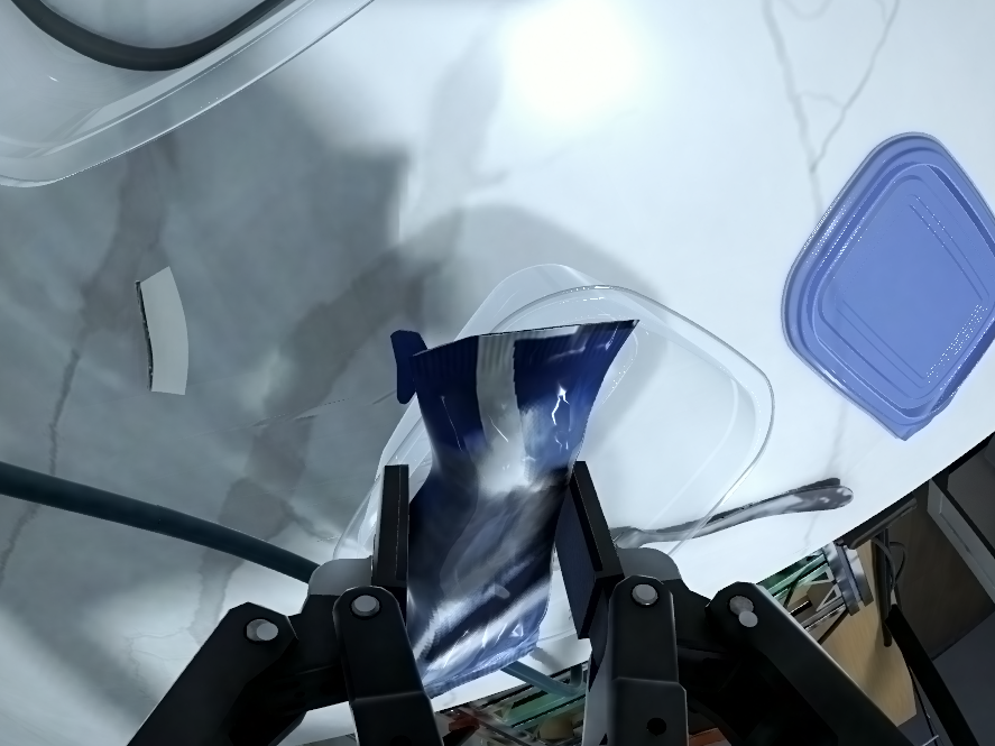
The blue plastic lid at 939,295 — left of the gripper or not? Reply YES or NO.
NO.

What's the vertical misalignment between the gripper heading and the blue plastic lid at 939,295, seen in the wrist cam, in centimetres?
That's 0.7 centimeters up, gripper frame.

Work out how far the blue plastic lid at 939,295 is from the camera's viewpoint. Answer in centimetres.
Approximately 23.7 centimeters.

